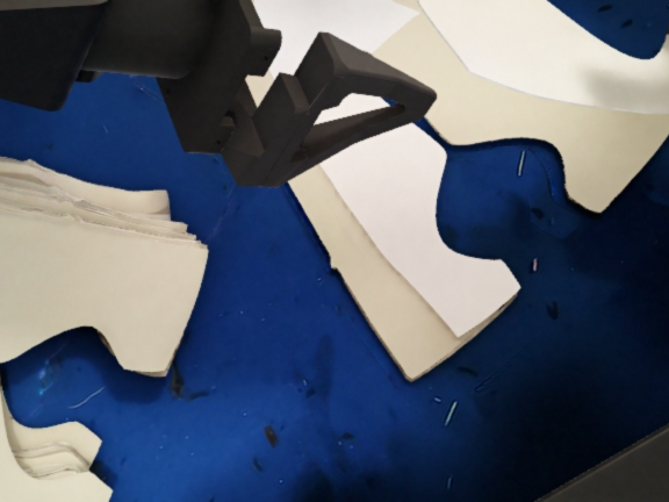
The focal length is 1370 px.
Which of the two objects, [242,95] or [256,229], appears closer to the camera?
[242,95]

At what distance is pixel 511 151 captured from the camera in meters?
0.914

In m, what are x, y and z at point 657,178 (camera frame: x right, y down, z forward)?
(0.214, -0.048, 0.906)

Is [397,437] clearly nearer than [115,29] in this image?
No

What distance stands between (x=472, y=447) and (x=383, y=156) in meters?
0.200

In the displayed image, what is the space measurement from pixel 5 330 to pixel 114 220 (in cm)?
10.0

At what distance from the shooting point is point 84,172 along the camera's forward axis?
922 millimetres

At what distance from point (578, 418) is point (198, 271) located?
0.260m

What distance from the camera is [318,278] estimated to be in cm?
89.8

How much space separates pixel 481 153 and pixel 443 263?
0.082 metres

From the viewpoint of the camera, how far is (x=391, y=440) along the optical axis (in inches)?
34.23

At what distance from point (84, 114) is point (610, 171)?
14.00 inches

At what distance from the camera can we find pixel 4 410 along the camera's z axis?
2.884ft

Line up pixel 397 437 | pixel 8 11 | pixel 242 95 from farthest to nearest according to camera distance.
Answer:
1. pixel 397 437
2. pixel 242 95
3. pixel 8 11

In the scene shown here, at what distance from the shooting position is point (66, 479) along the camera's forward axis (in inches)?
33.43

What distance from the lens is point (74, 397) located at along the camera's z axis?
88.4 cm

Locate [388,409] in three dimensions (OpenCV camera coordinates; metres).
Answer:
(0.034, 0.101, 0.875)

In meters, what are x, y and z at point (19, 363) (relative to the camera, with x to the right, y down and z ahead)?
(-0.205, 0.073, 0.892)

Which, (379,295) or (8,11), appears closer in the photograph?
(8,11)

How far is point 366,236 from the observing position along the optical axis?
89.8 centimetres

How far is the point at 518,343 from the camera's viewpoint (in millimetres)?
882

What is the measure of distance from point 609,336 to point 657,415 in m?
0.058

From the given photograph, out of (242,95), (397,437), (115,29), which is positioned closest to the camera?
(115,29)
